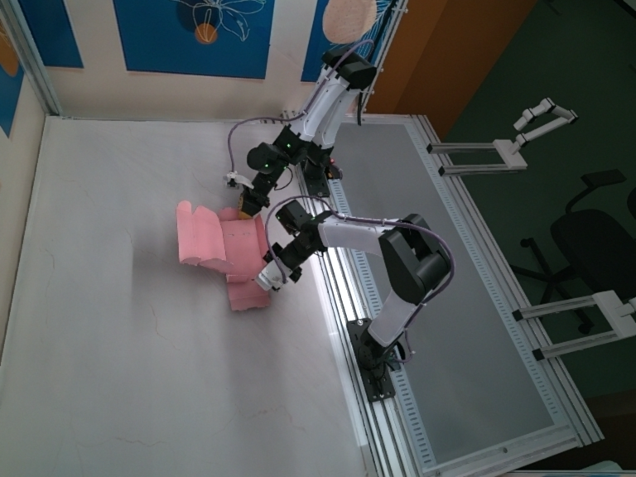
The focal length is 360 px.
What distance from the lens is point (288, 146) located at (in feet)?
3.122

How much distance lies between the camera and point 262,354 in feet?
2.824

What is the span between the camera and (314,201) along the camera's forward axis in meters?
1.149

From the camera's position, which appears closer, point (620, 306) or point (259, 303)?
point (259, 303)

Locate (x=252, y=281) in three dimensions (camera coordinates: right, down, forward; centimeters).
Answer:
(-17.0, 11.4, 94.8)

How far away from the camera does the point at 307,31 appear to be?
3.657 ft

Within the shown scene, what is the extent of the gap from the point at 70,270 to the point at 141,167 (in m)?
0.356

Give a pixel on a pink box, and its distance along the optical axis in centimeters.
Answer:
[240,265], 96.7 centimeters

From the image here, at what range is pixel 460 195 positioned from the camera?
4.359 feet

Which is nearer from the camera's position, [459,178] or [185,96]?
[185,96]

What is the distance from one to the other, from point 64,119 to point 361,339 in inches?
42.66

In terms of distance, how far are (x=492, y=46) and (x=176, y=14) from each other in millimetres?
1271

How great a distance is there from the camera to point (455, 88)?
1689 millimetres

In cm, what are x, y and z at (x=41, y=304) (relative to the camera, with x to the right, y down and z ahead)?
(-61.9, 14.7, 81.0)

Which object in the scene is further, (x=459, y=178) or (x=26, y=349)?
(x=459, y=178)

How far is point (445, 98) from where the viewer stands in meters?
1.728

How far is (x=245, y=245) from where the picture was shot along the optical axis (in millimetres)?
1004

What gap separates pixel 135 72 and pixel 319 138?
1.969ft
